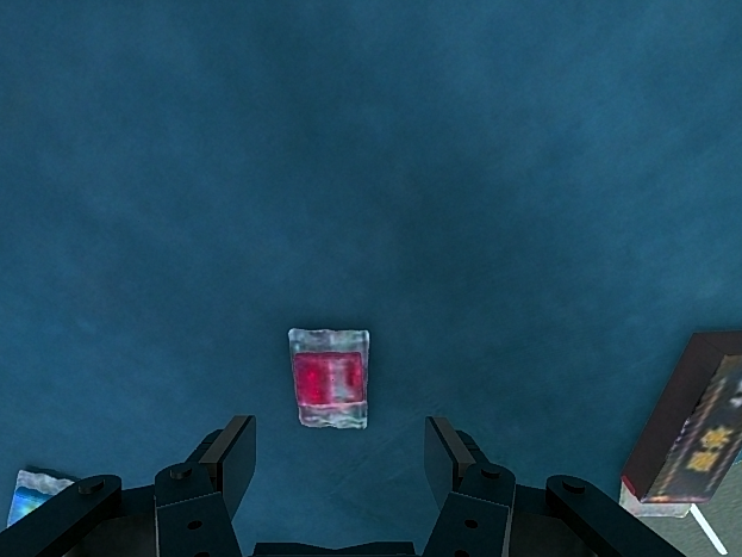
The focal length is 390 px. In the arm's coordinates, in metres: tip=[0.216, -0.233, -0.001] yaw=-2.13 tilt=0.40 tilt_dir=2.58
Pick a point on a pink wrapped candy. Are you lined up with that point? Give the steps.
Pink wrapped candy: at (334, 383)
Spot straight below the gripper: (343, 337)
Error right in the picture: about -0.005 m
Error up in the picture: about -0.026 m
Picture right, in the arm's axes = (cos(yaw), sin(yaw)) = (cos(-2.13), sin(-2.13)) = (-0.531, -0.848)
Picture up, in the arm's axes = (-sin(yaw), cos(yaw)) = (0.848, -0.531)
Move = error right * picture right + error up * picture up = -0.005 * (-0.531, -0.848) + (-0.026) * (0.848, -0.531) = (-0.019, 0.018) m
Target = tip + move = (0.216, -0.233) + (-0.019, 0.018) = (0.197, -0.215) m
Distance to move = sqrt((-0.019)^2 + 0.018^2) = 0.026 m
Lined up (within 0.02 m)? 0.026 >= 0.02, so no
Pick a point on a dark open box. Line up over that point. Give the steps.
Dark open box: at (690, 404)
Spot straight below the gripper: (343, 337)
Error right in the picture: about 0.189 m
Error up in the picture: about -0.033 m
Picture right, in the arm's axes = (cos(yaw), sin(yaw)) = (cos(-2.13), sin(-2.13)) = (-0.531, -0.848)
Picture up, in the arm's axes = (-sin(yaw), cos(yaw)) = (0.848, -0.531)
Move = error right * picture right + error up * picture up = 0.189 * (-0.531, -0.848) + (-0.033) * (0.848, -0.531) = (-0.128, -0.143) m
Target = tip + move = (0.216, -0.233) + (-0.128, -0.143) = (0.088, -0.376) m
Distance to move = sqrt((-0.128)^2 + (-0.143)^2) = 0.192 m
Already lined up (within 0.02 m)? 0.192 >= 0.02, so no
